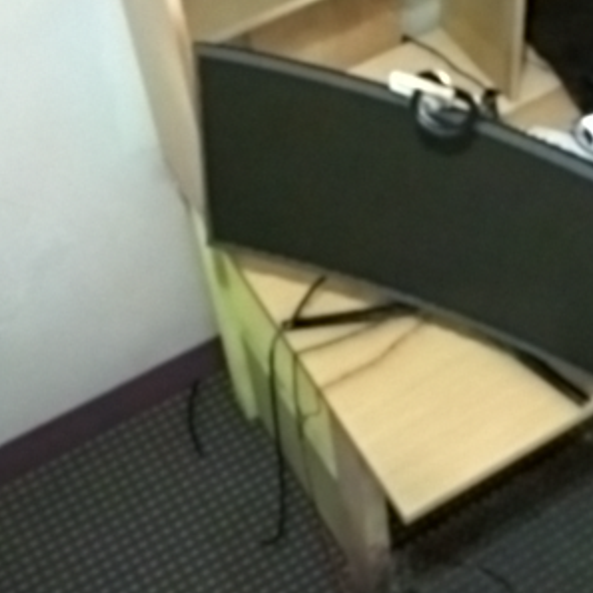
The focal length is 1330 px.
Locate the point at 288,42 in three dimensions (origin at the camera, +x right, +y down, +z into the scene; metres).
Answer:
(-0.015, -0.454, 2.371)

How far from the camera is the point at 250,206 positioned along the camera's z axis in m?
2.022

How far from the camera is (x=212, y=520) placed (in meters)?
2.883

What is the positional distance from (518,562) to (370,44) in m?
1.102

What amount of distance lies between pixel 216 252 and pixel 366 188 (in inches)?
25.66

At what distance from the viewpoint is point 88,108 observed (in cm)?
230.4

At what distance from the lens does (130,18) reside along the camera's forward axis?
2.110 metres

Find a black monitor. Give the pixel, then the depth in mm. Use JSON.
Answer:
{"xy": [386, 204], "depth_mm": 1907}

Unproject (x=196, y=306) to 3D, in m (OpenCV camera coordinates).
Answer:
(-0.211, 0.019, 2.871)

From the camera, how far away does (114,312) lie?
2747mm

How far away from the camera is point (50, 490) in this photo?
2962 millimetres

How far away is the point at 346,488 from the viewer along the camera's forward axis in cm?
234.0

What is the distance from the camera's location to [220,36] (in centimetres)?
192.6

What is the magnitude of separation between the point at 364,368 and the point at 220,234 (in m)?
0.314
